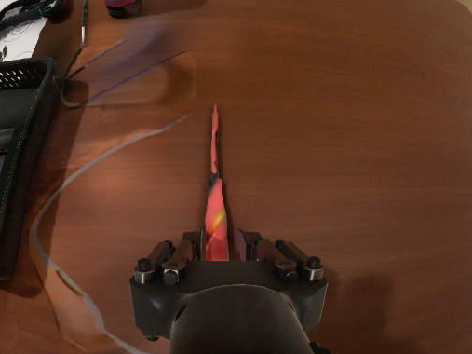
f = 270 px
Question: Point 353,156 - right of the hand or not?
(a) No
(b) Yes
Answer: (b)

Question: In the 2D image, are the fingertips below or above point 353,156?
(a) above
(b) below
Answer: (b)

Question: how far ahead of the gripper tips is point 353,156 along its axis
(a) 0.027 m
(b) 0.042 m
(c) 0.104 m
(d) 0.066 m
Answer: (b)

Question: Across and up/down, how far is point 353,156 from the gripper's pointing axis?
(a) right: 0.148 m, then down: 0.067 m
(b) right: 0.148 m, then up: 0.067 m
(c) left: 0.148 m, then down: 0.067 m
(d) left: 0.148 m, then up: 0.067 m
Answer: (b)

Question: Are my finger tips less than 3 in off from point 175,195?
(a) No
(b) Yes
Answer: (b)

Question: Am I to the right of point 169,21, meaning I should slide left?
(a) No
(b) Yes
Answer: (b)

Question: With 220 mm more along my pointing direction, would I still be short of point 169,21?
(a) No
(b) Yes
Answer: (a)

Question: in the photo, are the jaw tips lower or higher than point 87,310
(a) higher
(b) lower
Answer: (a)

